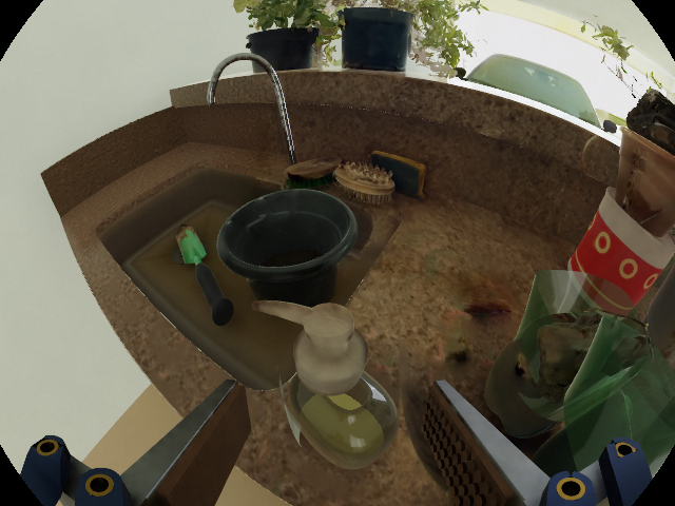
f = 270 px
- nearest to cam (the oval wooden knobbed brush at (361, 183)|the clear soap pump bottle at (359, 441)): The clear soap pump bottle
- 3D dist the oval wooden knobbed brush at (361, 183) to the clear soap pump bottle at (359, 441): 40 cm
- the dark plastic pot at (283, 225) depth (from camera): 47 cm
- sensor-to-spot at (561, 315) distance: 17 cm
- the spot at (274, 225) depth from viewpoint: 46 cm
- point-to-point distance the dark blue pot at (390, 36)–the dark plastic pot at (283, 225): 44 cm
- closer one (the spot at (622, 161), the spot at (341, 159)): The spot at (622, 161)
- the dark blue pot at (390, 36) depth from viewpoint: 41 cm
